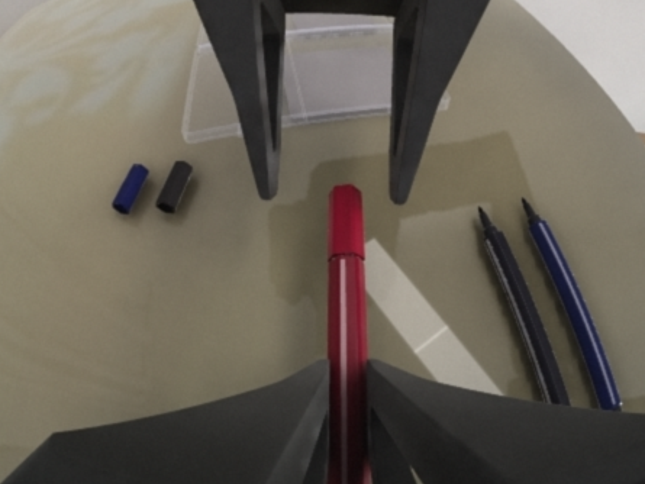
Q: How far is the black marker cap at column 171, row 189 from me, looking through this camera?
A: Roughly 15.8cm.
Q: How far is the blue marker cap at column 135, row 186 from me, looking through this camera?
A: Roughly 16.2cm.
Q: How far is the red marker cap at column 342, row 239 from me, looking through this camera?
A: Roughly 10.5cm.
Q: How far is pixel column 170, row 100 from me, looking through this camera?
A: Roughly 21.0cm.
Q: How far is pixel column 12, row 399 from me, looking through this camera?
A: Roughly 11.3cm.
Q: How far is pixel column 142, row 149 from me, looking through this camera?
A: Roughly 18.7cm.
